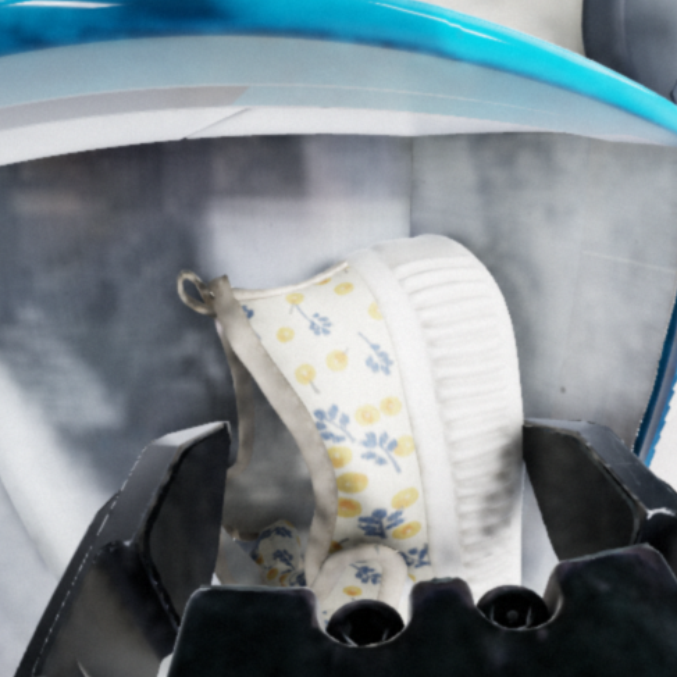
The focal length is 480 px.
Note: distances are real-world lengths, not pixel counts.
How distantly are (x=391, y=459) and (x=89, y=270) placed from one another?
0.275ft

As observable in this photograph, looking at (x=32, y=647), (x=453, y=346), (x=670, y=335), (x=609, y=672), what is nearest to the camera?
(x=609, y=672)

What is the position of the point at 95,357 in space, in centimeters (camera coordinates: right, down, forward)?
(-6.4, 0.5, 11.4)

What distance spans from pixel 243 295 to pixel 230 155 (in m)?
0.039

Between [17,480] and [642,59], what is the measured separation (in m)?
0.267

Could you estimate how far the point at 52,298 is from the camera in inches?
4.10

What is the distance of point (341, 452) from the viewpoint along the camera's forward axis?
92 mm

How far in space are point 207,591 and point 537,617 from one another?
0.072ft

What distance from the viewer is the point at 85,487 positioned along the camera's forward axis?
0.124 meters

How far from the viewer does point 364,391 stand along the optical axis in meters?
0.095

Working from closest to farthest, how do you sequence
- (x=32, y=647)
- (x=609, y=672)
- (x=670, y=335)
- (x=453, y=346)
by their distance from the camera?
(x=609, y=672)
(x=32, y=647)
(x=670, y=335)
(x=453, y=346)

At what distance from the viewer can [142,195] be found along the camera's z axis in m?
0.107

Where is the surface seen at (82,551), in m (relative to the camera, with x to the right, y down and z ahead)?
(-0.041, 0.033, 0.063)

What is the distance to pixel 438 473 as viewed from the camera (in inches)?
3.84

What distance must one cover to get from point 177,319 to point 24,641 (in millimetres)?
95

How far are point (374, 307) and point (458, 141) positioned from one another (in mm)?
55

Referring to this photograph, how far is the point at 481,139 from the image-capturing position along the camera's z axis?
0.109 meters

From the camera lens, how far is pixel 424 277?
10.1 centimetres

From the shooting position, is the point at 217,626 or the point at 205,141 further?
the point at 205,141

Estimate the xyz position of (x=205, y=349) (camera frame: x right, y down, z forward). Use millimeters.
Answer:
(-37, 3, 129)

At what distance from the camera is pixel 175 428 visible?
132 millimetres

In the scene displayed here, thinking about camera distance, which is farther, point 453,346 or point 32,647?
point 453,346

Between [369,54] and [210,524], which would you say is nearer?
[369,54]
